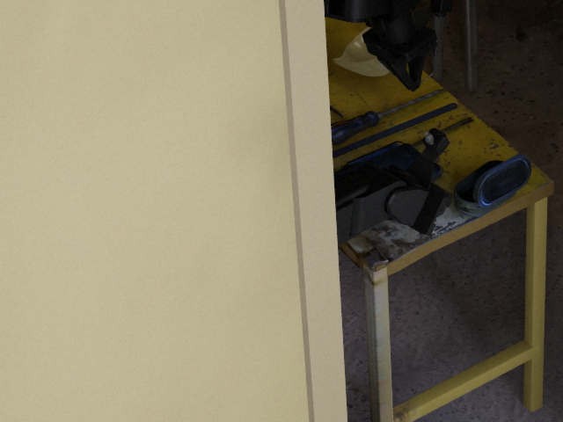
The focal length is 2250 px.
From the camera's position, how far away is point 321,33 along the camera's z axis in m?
1.961

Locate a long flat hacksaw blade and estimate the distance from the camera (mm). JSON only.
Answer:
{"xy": [441, 112], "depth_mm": 3514}

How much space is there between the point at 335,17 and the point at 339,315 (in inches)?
45.58

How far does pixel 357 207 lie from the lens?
3021mm

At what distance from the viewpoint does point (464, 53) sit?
4.288m

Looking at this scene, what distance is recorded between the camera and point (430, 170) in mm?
3135

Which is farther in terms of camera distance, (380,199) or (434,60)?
(434,60)

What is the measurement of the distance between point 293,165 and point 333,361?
10.92 inches

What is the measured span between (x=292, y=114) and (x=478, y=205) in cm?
137.0

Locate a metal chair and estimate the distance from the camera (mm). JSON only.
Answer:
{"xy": [467, 21], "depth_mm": 4235}

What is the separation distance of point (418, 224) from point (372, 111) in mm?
395

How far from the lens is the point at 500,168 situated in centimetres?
327.5

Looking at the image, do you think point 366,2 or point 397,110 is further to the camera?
point 397,110

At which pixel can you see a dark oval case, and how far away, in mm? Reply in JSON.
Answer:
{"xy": [481, 197], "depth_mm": 3281}

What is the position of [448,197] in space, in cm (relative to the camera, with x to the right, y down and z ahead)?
(23.1, -1.9, 313.0)

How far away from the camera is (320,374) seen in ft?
7.196

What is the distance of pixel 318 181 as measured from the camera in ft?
6.733

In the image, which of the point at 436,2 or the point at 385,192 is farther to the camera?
the point at 436,2

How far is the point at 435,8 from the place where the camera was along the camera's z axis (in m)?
3.383

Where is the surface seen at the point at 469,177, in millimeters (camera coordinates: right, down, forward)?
(279, -50, 3351)
